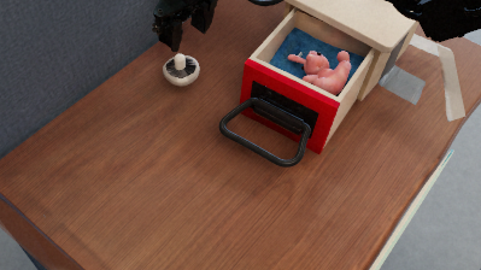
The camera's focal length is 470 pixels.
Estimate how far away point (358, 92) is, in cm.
60.0
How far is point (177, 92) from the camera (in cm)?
60.7
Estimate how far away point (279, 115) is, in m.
0.534
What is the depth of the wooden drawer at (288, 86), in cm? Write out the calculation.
Actual size: about 13.8 cm
Edge pixels: (244, 63), (344, 116)
Size in the image = sqrt((344 - 244)^2 + (116 - 63)^2) = 113 px
Depth = focal length * actual size / size in the image = 470 * 13.8 / 113 = 57.4 cm
